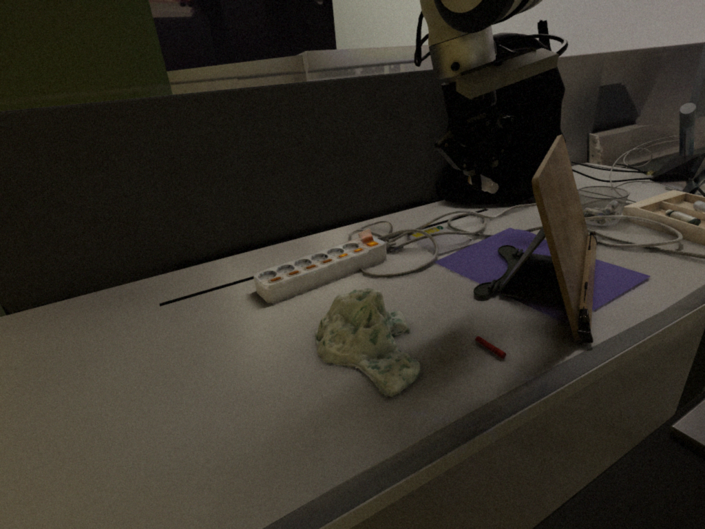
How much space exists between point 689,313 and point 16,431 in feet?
3.397

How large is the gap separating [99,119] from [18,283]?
388 mm

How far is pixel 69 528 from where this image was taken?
0.424 metres

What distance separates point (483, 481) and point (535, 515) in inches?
6.08

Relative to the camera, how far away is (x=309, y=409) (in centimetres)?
54.6

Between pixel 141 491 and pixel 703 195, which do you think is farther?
pixel 703 195

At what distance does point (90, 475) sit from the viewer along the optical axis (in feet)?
1.577

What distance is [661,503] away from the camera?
0.347 meters

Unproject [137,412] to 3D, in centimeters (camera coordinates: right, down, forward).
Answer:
(-30.3, 20.9, 56.8)

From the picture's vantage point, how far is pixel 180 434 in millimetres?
525

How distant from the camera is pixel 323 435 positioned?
505mm

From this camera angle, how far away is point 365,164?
1.150 metres

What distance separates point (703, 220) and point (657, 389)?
0.804m

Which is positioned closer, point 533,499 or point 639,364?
point 533,499

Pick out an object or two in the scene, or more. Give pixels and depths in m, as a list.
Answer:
- white power strip (337, 259): 0.878 m
- cloth (375, 353): 0.626 m
- light grey cable (436, 250): 0.937 m
- brown wooden book stand (553, 286): 0.768 m
- black angular box (672, 175): 1.246 m

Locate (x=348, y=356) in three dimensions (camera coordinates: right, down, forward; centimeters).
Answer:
(-0.7, 14.1, 61.8)

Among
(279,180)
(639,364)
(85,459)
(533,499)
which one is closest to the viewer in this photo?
(85,459)

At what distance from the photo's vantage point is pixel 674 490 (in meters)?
0.356
